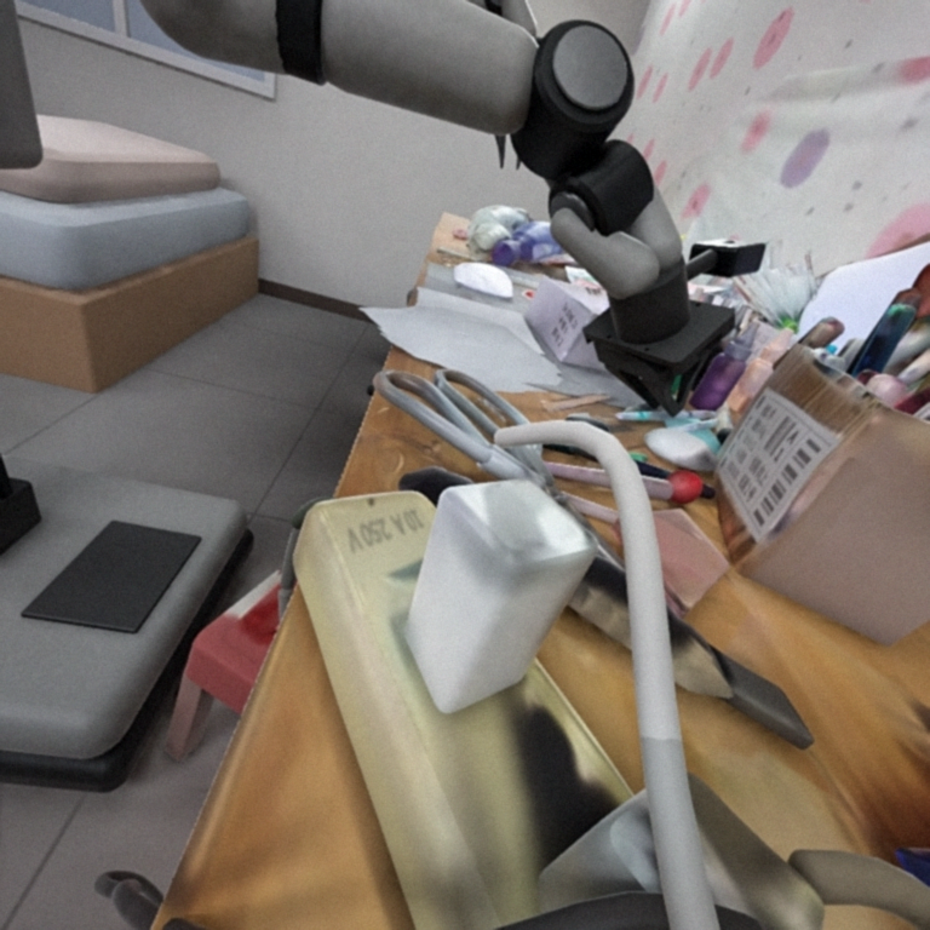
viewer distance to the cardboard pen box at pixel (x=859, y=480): 8.7 in
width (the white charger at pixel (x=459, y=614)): 1.5 in
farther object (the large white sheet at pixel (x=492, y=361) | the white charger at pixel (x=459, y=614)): the large white sheet
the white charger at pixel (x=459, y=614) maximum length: 2.4 in
